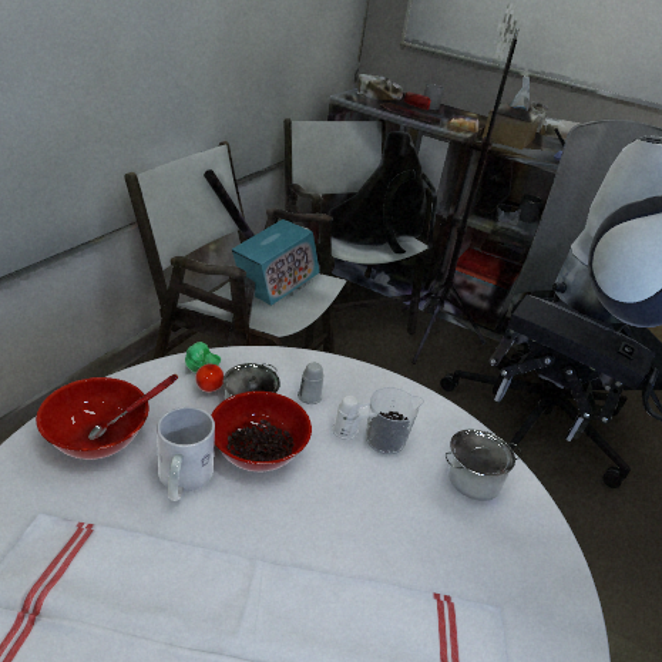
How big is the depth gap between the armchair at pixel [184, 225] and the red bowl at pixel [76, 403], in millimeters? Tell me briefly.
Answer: It's 964 mm farther away.
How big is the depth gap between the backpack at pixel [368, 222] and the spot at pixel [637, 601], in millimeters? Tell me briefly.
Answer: It's 652 mm farther away.
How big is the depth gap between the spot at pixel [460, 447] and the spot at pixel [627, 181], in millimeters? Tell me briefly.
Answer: It's 411 mm farther away.
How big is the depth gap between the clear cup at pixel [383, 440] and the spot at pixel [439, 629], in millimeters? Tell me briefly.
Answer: It's 216 mm farther away.
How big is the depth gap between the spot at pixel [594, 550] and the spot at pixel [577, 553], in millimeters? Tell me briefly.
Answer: It's 922 mm farther away.
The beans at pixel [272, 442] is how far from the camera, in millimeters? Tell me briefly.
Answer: That's 990 mm.
